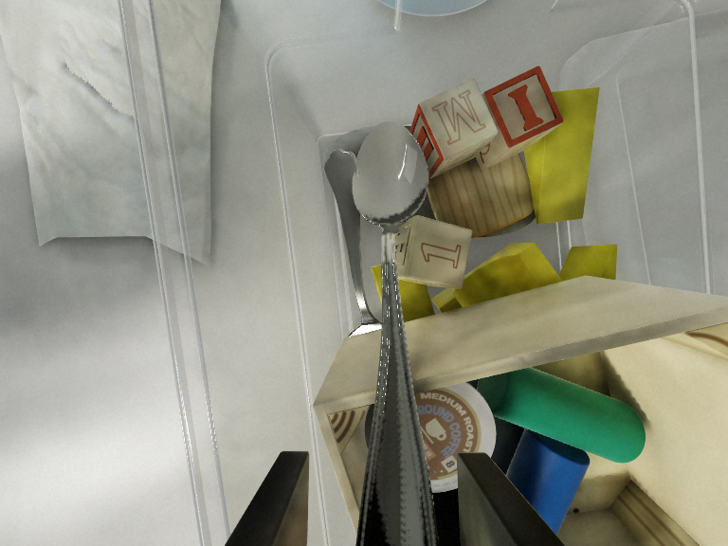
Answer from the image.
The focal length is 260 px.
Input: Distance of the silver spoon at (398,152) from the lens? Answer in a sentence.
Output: In camera coordinates, the silver spoon at (398,152) has a depth of 155 mm.
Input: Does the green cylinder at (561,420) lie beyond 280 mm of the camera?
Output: no
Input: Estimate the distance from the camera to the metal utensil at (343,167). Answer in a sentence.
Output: As far as I can tell, the metal utensil at (343,167) is 154 mm from the camera.
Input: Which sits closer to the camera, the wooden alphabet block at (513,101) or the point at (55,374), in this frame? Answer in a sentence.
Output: Of the wooden alphabet block at (513,101) and the point at (55,374), the one in front from the camera's view is the wooden alphabet block at (513,101).
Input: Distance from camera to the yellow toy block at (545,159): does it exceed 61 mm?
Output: yes
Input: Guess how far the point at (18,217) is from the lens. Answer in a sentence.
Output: The point at (18,217) sits 173 mm from the camera.
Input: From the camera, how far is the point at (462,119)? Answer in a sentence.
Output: In camera coordinates, the point at (462,119) has a depth of 125 mm.
